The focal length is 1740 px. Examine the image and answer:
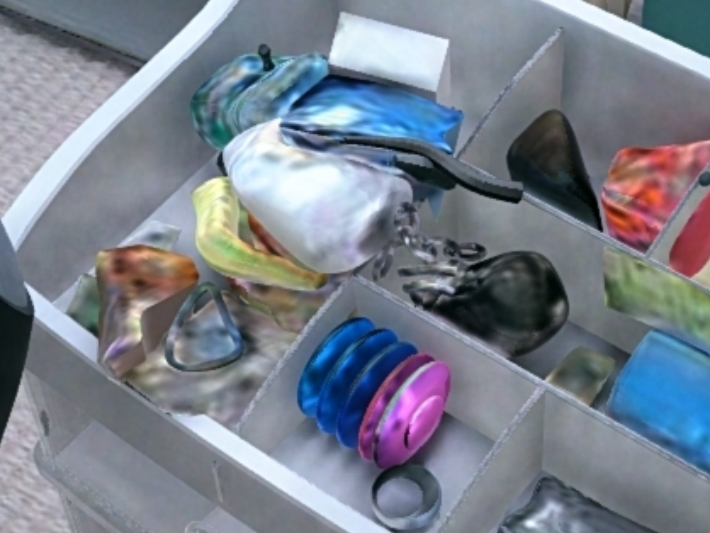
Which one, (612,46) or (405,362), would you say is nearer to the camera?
(405,362)

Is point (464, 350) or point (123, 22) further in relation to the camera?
point (123, 22)

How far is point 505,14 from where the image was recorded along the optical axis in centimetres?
48.1

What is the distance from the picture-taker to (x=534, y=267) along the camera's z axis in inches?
16.95

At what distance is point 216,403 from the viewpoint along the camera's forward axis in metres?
0.43

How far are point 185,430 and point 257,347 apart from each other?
3.1 centimetres

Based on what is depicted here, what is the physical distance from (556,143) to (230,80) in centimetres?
9.3

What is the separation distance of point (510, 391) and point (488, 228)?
0.190ft

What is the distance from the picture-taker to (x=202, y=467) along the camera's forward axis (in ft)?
1.42

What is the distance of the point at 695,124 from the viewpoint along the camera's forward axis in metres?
0.46

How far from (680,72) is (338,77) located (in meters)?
0.09

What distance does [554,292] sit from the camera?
16.87 inches

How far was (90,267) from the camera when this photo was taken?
489mm

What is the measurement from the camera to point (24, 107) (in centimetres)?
80.9

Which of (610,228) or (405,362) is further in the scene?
(610,228)

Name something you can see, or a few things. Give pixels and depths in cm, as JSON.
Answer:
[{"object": "small white box", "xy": [388, 63], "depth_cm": 45.9}, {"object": "white packet", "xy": [289, 206], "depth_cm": 42.5}]

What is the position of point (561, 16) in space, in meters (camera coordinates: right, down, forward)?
(0.055, -0.067, 0.467)

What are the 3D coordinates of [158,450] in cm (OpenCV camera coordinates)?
(-5.0, 4.7, 44.3)
